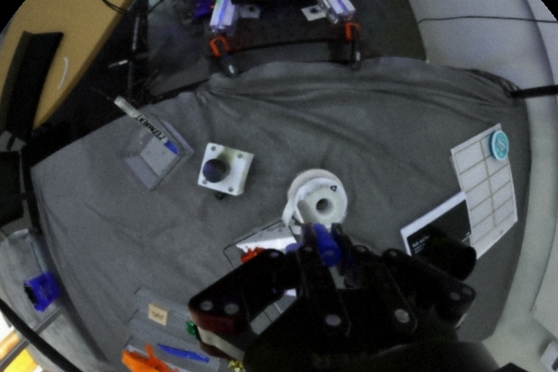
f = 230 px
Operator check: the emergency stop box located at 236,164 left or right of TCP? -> left
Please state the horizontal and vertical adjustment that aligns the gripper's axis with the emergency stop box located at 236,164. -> 10.0 centimetres to the left, 2.5 centimetres up
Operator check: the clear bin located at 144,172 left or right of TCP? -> left
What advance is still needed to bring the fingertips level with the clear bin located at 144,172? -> about 21.8 centimetres
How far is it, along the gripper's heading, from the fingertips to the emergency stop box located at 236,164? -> about 21.7 centimetres
